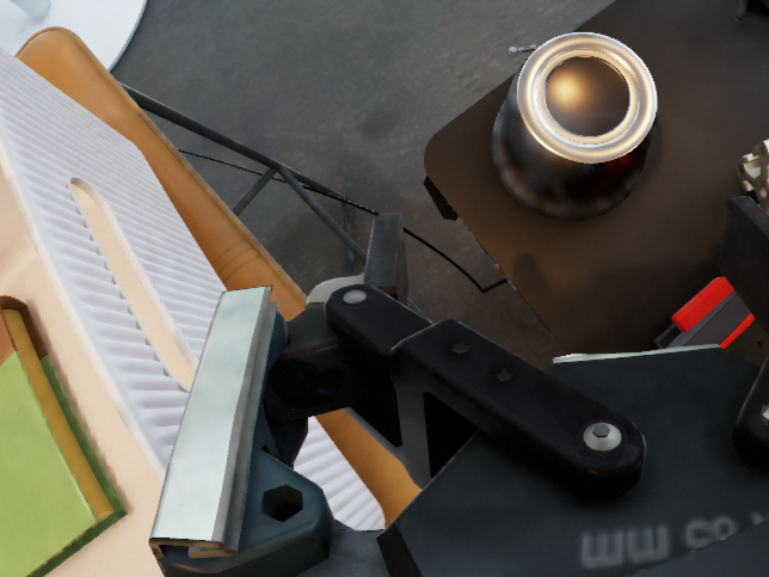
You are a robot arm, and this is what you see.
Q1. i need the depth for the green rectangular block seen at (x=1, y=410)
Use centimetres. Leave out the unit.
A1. 29.2

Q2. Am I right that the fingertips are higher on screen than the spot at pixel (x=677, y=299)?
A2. Yes.

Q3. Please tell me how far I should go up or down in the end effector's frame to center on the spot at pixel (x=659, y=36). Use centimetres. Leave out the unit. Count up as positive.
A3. 2.5

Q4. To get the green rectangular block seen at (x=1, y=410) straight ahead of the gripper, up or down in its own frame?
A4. down

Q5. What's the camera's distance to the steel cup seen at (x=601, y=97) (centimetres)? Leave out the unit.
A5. 24.0

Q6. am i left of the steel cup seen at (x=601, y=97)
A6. Yes.

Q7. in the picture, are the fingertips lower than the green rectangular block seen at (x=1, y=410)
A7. No.

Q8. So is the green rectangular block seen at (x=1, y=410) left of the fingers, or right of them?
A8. left

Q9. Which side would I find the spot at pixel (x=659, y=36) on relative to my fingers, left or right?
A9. right

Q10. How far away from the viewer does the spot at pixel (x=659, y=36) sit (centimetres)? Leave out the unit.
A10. 31.3

